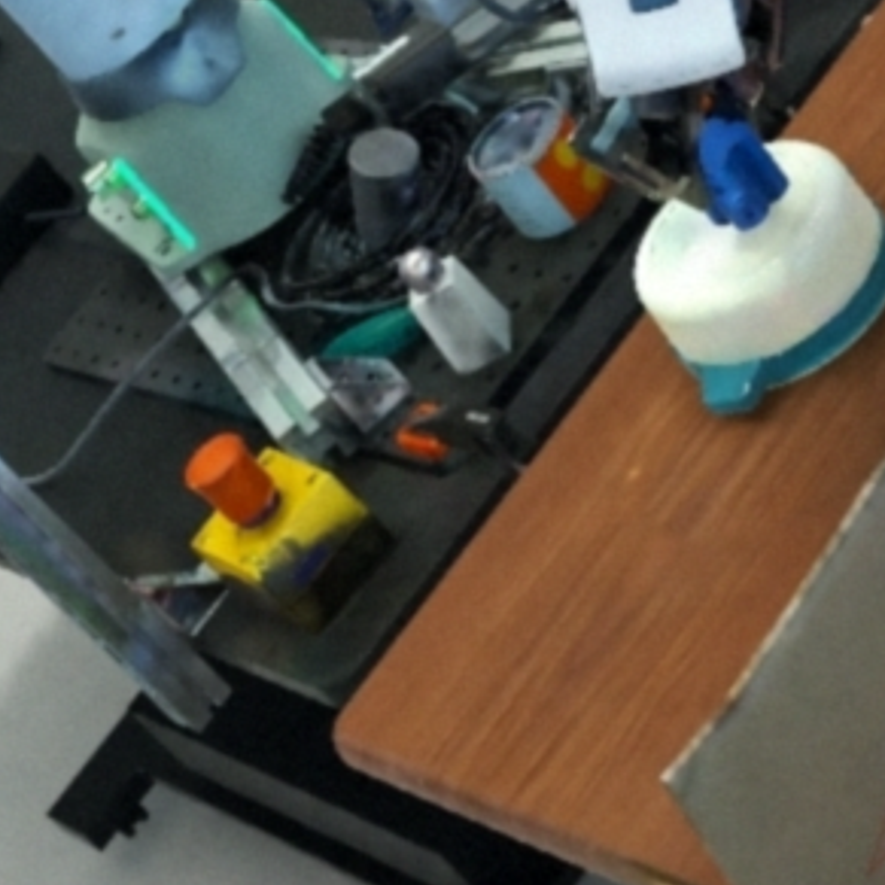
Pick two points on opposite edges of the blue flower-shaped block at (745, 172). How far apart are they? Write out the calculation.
Actual size ~ 5.3 cm
Opposite edges: (745, 122), (745, 231)
Size in pixels = 231 - 122 = 109 px
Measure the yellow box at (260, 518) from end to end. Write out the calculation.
Actual size ~ 11.5 cm
Opposite edges: (188, 464), (355, 589)
Size in pixels = sqrt((355 - 188)**2 + (589 - 464)**2) = 209 px
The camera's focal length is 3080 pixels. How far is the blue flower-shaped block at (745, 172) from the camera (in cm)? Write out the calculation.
Depth = focal length * actual size / size in pixels = 3080 * 5.3 / 109 = 149.8 cm
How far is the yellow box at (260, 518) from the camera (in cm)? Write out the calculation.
Depth = focal length * actual size / size in pixels = 3080 * 11.5 / 209 = 169.5 cm
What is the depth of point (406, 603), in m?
1.658
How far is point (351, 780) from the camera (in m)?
2.482
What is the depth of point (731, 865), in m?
1.159
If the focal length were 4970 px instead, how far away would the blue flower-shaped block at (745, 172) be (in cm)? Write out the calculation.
Depth = focal length * actual size / size in pixels = 4970 * 5.3 / 109 = 241.7 cm
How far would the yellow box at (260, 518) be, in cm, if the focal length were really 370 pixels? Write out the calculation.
Depth = focal length * actual size / size in pixels = 370 * 11.5 / 209 = 20.4 cm
